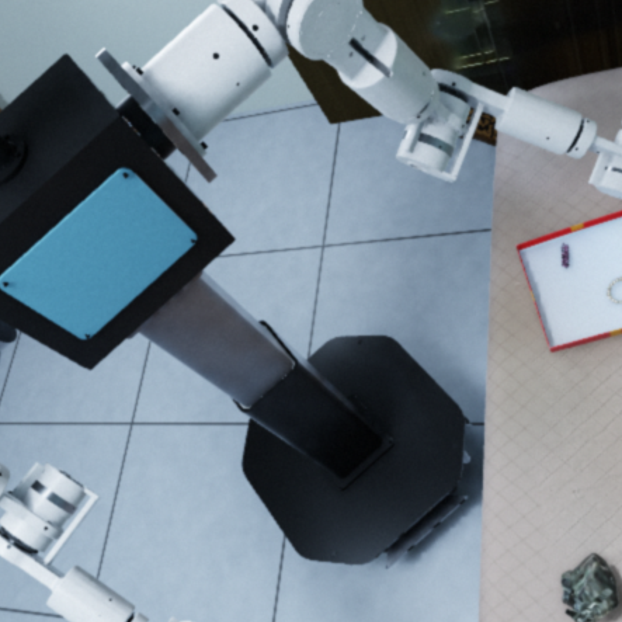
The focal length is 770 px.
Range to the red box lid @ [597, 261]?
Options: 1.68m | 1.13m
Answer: 1.68m
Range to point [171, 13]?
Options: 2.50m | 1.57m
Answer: 2.50m
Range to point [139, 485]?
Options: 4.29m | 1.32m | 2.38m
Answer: 2.38m
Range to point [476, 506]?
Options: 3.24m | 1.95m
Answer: 1.95m
